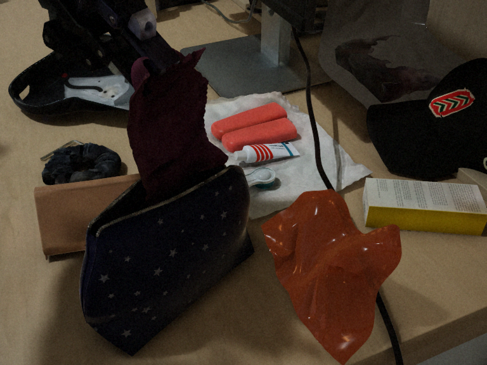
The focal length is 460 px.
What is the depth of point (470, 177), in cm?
57.7
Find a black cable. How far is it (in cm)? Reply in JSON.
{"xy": [318, 160], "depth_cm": 53.3}
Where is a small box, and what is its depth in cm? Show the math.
Pixel: (435, 206)
Opposite edges: (422, 231), (426, 181)
Span in the image = √((426 − 422)² + (231 − 181)²) = 50 px
Real span ≈ 6.0 cm
Distance = focal length × real span ÷ span in the image = 460 × 6.0 ÷ 50 = 55.2 cm
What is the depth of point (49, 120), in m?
0.722
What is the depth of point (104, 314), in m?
0.380
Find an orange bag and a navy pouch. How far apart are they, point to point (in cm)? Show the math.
Orange bag: at (304, 234), depth ≈ 45.2 cm
Navy pouch: at (161, 266), depth ≈ 38.5 cm
Offset in the image plane ≈ 12.9 cm
Depth offset = 45.2 − 38.5 = 6.7 cm
Straight-line distance = √(offset in the image plane² + depth offset²) = √(12.9² + 6.7²) = 14.5 cm
